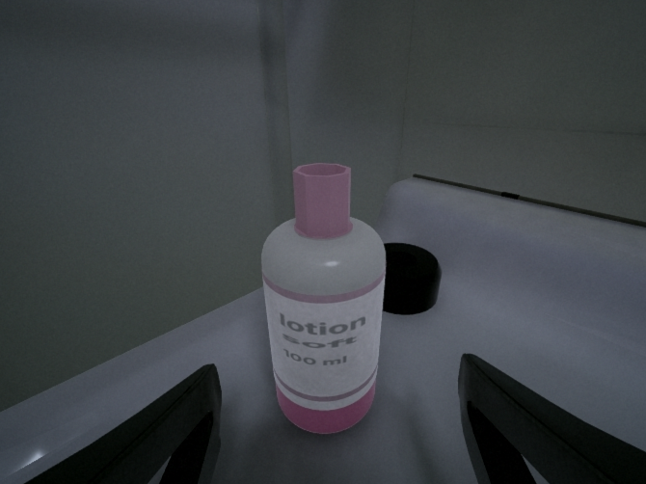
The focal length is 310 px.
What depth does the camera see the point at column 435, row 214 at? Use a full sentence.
Measured from the camera, the point at column 435, row 214 is 230 mm away.
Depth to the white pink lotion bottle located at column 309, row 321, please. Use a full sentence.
The range from the camera to the white pink lotion bottle located at column 309, row 321 is 96 mm.
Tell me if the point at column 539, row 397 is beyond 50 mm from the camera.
yes
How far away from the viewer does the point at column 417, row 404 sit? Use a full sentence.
From the lens, the point at column 417, row 404 is about 132 mm away.
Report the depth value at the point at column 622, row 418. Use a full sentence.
Measured from the camera, the point at column 622, row 418 is 122 mm away.
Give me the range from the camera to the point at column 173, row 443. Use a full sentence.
The distance between the lens and the point at column 173, row 443 is 68 mm.
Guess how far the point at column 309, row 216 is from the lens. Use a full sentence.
The distance from the camera to the point at column 309, row 216 is 95 mm.
